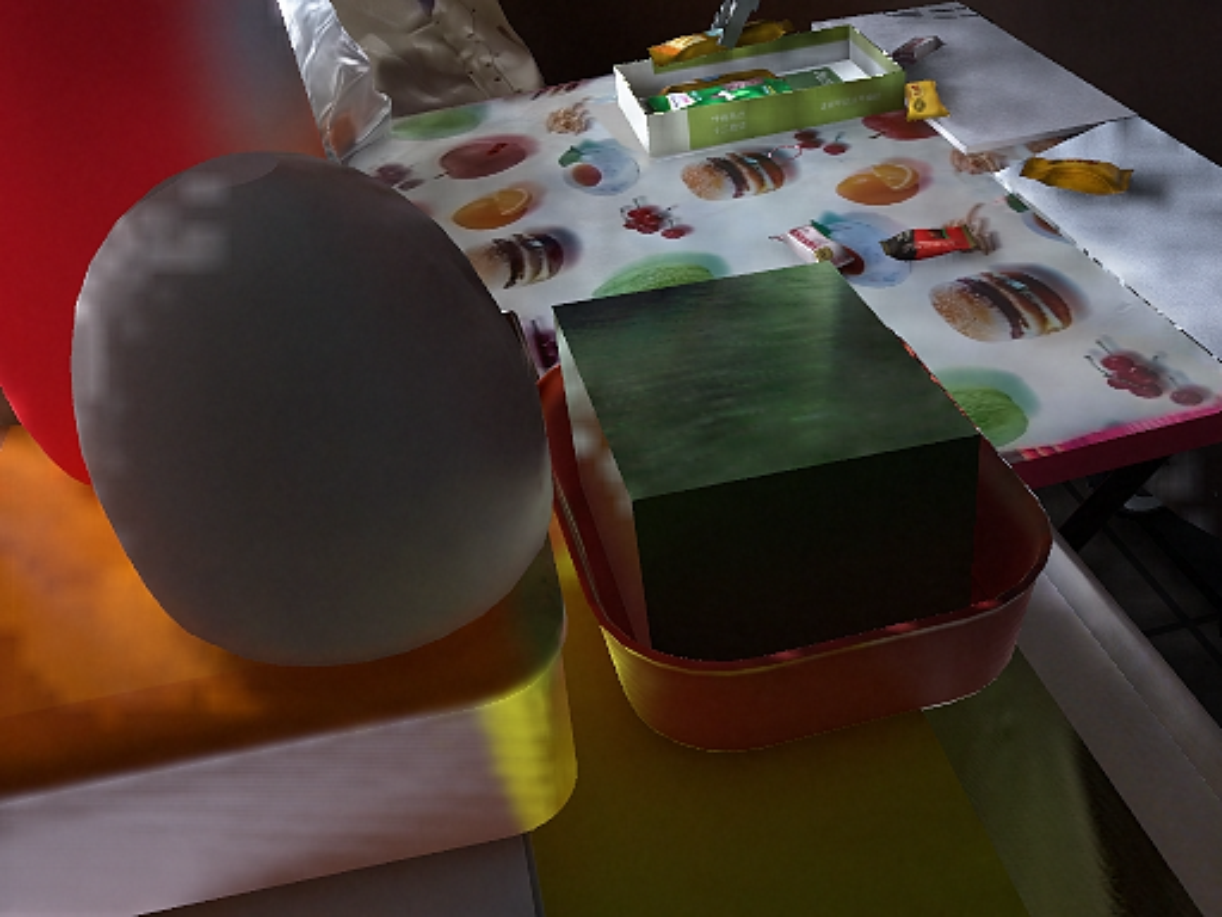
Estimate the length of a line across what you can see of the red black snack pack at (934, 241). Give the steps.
True size ≈ 6.6 cm
Edge pixels: (883, 248), (970, 237)
Size in pixels = √((970 − 883)² + (248 − 237)²) = 88 px
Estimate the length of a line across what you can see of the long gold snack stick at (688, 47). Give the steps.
True size ≈ 6.5 cm
Edge pixels: (651, 57), (717, 40)
Size in pixels = √((717 − 651)² + (57 − 40)²) = 68 px
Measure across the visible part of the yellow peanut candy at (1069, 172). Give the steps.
True size ≈ 8.1 cm
Edge pixels: (1026, 164), (1128, 183)
Size in pixels = √((1128 − 1026)² + (183 − 164)²) = 104 px
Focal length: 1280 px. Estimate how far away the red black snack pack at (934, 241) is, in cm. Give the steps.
Depth = focal length × true size ÷ size in pixels = 1280 × 6.6 ÷ 88 = 96.0 cm
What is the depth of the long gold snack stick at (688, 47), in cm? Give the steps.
Depth = focal length × true size ÷ size in pixels = 1280 × 6.5 ÷ 68 = 122.4 cm
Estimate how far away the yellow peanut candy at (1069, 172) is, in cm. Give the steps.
Depth = focal length × true size ÷ size in pixels = 1280 × 8.1 ÷ 104 = 99.7 cm
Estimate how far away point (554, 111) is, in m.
1.317
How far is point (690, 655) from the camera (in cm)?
48.3
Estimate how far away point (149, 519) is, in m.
0.328
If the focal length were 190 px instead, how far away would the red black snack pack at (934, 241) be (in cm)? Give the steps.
Depth = focal length × true size ÷ size in pixels = 190 × 6.6 ÷ 88 = 14.2 cm
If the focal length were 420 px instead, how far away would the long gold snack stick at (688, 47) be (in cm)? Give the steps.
Depth = focal length × true size ÷ size in pixels = 420 × 6.5 ÷ 68 = 40.1 cm
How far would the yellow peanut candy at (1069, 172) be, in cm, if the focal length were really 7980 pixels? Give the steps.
Depth = focal length × true size ÷ size in pixels = 7980 × 8.1 ÷ 104 = 621.5 cm
